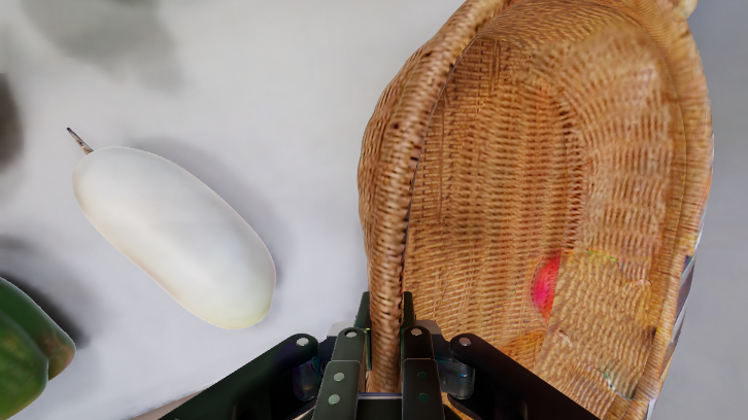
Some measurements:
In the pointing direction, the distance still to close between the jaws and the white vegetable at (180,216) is 0.6 centimeters.
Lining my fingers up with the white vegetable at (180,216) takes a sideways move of 11.1 centimeters to the left.
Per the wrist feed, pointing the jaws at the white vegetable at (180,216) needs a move up.
